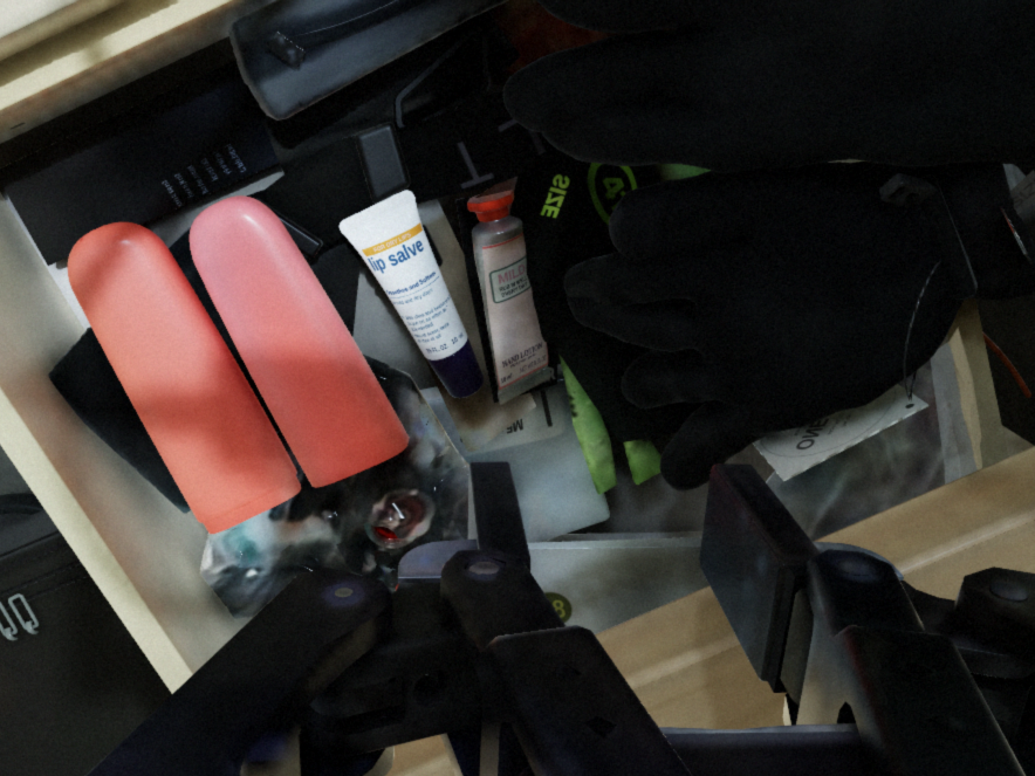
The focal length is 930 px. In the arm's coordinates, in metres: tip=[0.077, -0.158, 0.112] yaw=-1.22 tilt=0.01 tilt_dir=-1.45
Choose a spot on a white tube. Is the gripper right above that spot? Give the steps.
White tube: pixel (385, 246)
Spot straight below the gripper: (511, 281)
Offset right in the picture ≈ -0.047 m
Offset up in the picture ≈ 0.014 m
Picture right, in the arm's axes = (cos(yaw), sin(yaw)) = (cos(-1.22), sin(-1.22)) = (0.344, -0.939)
Picture up, in the arm's axes = (-sin(yaw), cos(yaw)) = (0.939, 0.344)
Move = offset right * picture right + offset up * picture up = -0.047 * (0.344, -0.939) + 0.014 * (0.939, 0.344) = (-0.003, 0.049) m
New position = tip + move = (0.077, -0.158) + (-0.003, 0.049) = (0.074, -0.109) m
Distance to move = sqrt((-0.003)^2 + 0.049^2) = 0.049 m
Lined up (within 0.02 m)? 0.049 >= 0.02, so no
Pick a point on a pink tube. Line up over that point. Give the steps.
Pink tube: pixel (522, 334)
Spot straight below the gripper: (511, 281)
Offset right in the picture ≈ 0.006 m
Offset up in the picture ≈ -0.022 m
Picture right, in the arm's axes = (cos(yaw), sin(yaw)) = (cos(-1.22), sin(-1.22)) = (0.344, -0.939)
Picture up, in the arm's axes = (-sin(yaw), cos(yaw)) = (0.939, 0.344)
Move = offset right * picture right + offset up * picture up = 0.006 * (0.344, -0.939) + (-0.022) * (0.939, 0.344) = (-0.019, -0.013) m
New position = tip + move = (0.077, -0.158) + (-0.019, -0.013) = (0.058, -0.171) m
Distance to move = sqrt((-0.019)^2 + (-0.013)^2) = 0.023 m
Lined up before the move (within 0.02 m)? 0.023 >= 0.02, so no
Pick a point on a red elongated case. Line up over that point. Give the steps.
Red elongated case: pixel (142, 295)
Spot straight below the gripper: (511, 281)
Offset right in the picture ≈ -0.133 m
Offset up in the picture ≈ -0.005 m
Picture right, in the arm's axes = (cos(yaw), sin(yaw)) = (cos(-1.22), sin(-1.22)) = (0.344, -0.939)
Picture up, in the arm's axes = (-sin(yaw), cos(yaw)) = (0.939, 0.344)
Move = offset right * picture right + offset up * picture up = -0.133 * (0.344, -0.939) + (-0.005) * (0.939, 0.344) = (-0.050, 0.123) m
New position = tip + move = (0.077, -0.158) + (-0.050, 0.123) = (0.027, -0.035) m
Distance to move = sqrt((-0.050)^2 + 0.123^2) = 0.133 m
Lined up before the move (within 0.02 m)? 0.133 >= 0.02, so no
